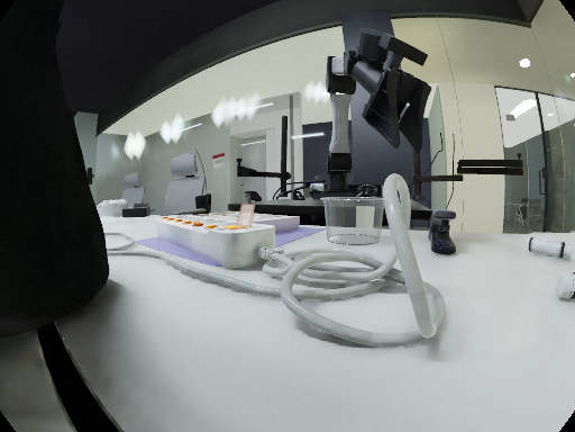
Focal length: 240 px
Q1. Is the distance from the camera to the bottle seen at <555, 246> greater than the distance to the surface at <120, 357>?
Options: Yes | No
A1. Yes

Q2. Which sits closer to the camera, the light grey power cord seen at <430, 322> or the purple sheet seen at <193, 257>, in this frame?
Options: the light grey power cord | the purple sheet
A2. the light grey power cord

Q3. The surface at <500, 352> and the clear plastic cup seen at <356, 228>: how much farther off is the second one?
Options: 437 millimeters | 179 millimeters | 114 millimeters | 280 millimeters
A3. 280 millimeters

